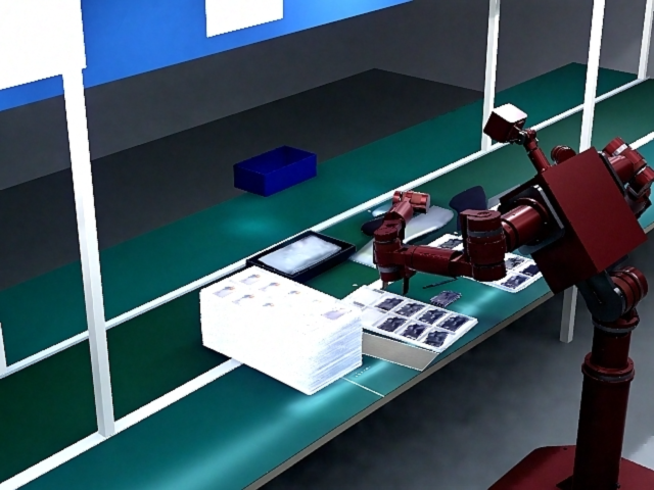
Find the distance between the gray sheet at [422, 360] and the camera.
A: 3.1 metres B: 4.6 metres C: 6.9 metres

A: 3.1 metres

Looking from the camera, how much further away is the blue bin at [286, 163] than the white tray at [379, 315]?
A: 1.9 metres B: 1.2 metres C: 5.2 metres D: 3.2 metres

B: 1.2 metres

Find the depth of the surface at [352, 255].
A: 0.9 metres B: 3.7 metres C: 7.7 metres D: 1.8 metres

B: 3.7 metres

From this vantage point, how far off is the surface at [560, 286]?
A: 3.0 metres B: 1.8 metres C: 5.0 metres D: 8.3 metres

A: 3.0 metres

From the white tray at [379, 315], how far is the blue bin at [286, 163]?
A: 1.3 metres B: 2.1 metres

A: 1.3 metres

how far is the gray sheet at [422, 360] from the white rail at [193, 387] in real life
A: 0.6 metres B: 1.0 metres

A: 0.6 metres

